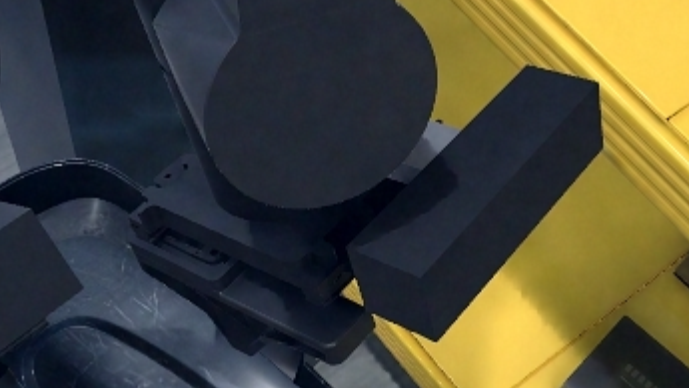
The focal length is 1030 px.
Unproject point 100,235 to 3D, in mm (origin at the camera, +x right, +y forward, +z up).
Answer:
(-116, 494, -20)

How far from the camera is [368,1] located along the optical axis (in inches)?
8.89

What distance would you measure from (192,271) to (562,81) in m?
0.140

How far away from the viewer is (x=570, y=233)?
3.915 ft

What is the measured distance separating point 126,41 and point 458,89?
0.695 metres

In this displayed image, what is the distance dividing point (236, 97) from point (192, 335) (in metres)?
0.262

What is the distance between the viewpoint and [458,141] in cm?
29.6

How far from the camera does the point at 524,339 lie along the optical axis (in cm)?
111.6

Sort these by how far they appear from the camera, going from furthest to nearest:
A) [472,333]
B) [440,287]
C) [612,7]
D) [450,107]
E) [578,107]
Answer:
[450,107], [472,333], [612,7], [578,107], [440,287]

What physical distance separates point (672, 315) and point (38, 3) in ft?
2.703

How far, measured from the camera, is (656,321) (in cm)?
114.5

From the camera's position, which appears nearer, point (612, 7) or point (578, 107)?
point (578, 107)

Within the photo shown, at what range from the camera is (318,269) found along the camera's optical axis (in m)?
0.323

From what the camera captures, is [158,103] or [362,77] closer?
[362,77]

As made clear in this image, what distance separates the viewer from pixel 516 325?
1123 mm

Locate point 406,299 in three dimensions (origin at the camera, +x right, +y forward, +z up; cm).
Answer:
(1.6, 26.9, -2.8)

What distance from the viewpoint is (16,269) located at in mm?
255

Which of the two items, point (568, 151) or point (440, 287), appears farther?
point (568, 151)

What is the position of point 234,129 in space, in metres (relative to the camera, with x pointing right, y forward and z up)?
(-0.025, 0.232, 0.015)

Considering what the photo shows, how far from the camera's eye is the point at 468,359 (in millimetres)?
1096

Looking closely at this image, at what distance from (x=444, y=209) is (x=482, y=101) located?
3.354ft

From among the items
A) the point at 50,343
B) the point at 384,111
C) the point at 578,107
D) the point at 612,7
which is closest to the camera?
the point at 384,111

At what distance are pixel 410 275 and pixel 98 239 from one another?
26.9 centimetres
